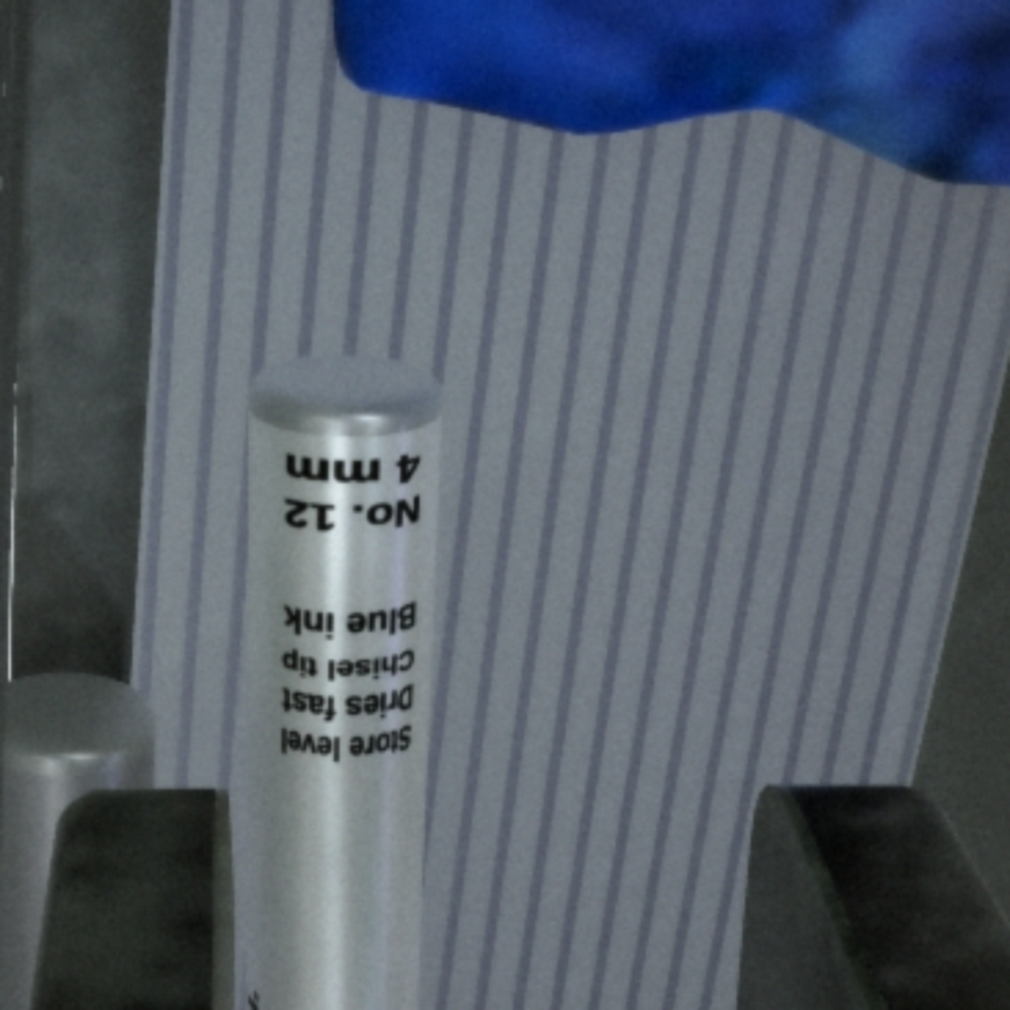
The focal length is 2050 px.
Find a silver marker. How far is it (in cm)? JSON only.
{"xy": [338, 749], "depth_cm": 13.8}
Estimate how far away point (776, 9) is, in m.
0.126
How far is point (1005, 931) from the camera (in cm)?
7.1
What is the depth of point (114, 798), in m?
0.080
